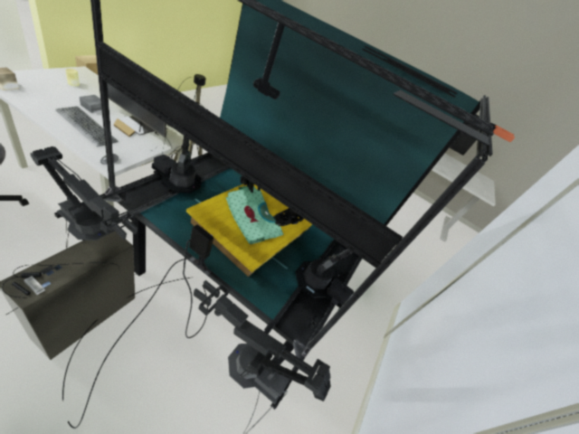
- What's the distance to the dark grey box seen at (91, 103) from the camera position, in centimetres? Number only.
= 187
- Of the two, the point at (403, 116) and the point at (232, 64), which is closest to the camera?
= point at (403, 116)
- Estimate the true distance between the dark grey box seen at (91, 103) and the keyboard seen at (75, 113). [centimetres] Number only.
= 12
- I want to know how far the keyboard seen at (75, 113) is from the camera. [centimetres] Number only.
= 181
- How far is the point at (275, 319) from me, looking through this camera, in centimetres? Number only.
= 125
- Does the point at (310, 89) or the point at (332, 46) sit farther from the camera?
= point at (310, 89)
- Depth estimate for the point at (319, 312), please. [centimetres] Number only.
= 136
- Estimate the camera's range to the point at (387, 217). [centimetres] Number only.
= 155
